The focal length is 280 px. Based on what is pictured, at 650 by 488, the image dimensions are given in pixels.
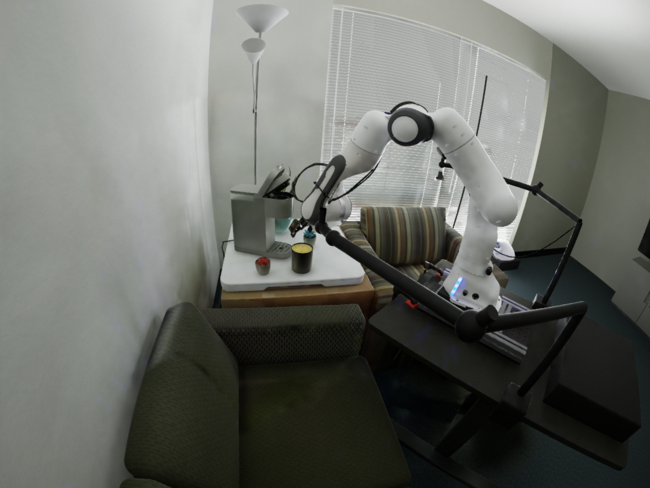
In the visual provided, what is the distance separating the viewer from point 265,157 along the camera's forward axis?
1.781 metres

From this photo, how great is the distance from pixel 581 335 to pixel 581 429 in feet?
1.098

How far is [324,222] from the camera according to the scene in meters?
0.621

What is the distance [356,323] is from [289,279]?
311 mm

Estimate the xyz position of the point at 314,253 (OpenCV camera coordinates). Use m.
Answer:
(-0.048, 0.042, 1.286)

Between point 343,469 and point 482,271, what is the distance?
0.737 meters

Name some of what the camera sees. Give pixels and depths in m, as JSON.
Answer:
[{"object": "grey machine", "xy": [258, 230], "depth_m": 1.167}, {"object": "candle", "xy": [301, 253], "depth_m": 1.076}]

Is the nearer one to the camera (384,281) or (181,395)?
(181,395)

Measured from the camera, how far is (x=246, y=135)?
5.515 ft

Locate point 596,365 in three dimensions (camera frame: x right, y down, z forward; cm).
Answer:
(83.5, 37.1, 50.9)

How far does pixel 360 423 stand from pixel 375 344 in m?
0.519

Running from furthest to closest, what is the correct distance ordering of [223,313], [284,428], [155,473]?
1. [223,313]
2. [284,428]
3. [155,473]

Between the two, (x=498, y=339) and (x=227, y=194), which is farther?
(x=227, y=194)

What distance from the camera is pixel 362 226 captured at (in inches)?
65.33

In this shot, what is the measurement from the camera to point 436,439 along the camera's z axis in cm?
108.3

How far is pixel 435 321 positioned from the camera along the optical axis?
849 millimetres

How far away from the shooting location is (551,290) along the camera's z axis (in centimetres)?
83.8

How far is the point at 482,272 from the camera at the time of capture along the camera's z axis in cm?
76.8
